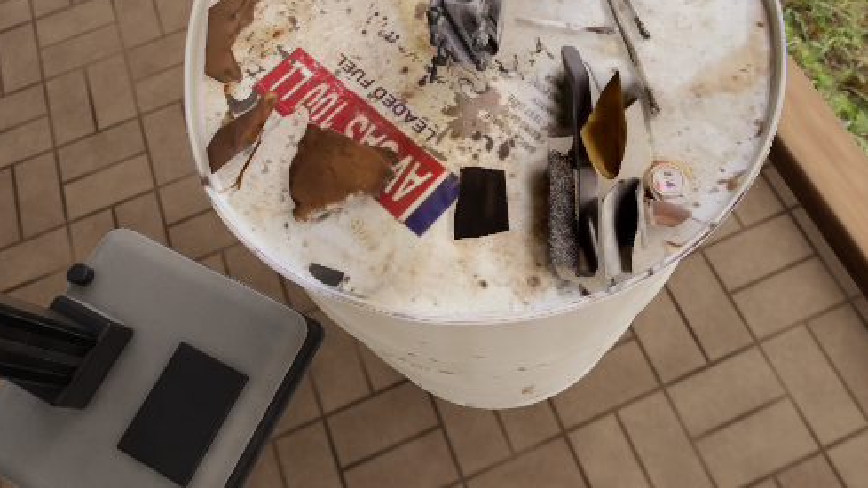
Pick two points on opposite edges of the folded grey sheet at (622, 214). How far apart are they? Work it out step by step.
Real span ≈ 8.0 cm
Endpoints: (620, 179), (626, 272)
Apparent span = √((626 - 620)² + (272 - 179)²) = 93 px
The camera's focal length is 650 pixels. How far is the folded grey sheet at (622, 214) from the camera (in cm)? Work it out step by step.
Depth = focal length × real span / apparent span = 650 × 8.0 / 93 = 55.9 cm
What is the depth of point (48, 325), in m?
1.023
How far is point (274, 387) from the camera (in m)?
1.198
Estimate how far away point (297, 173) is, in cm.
58.3
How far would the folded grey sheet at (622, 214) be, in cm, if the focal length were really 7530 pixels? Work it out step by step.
Depth = focal length × real span / apparent span = 7530 × 8.0 / 93 = 647.7 cm
